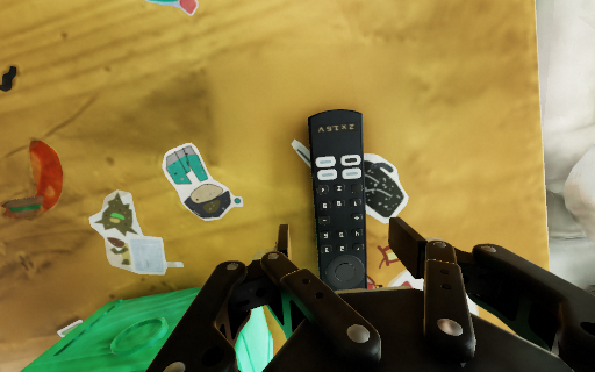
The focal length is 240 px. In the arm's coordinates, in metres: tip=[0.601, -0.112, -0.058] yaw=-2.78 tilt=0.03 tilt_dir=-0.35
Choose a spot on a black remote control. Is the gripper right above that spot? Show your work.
Black remote control: at (325, 129)
Going straight down, the gripper lands at: (336, 226)
Gap right in the picture ≈ -0.006 m
Gap up in the picture ≈ 0.067 m
Picture right, in the arm's axes = (cos(yaw), sin(yaw)) = (cos(-2.78), sin(-2.78)) = (-0.935, -0.354)
Picture up, in the arm's axes = (-sin(yaw), cos(yaw)) = (0.354, -0.935)
Move = gap right × picture right + gap up × picture up = -0.006 × (-0.935, -0.354) + 0.067 × (0.354, -0.935) = (0.029, -0.061) m
Goal = tip + move = (0.601, -0.112) + (0.029, -0.061) = (0.630, -0.173) m
Distance to move = √(0.029² + (-0.061)²) = 0.068 m
Lined up (within 0.02 m)? 0.068 ≥ 0.02, so no
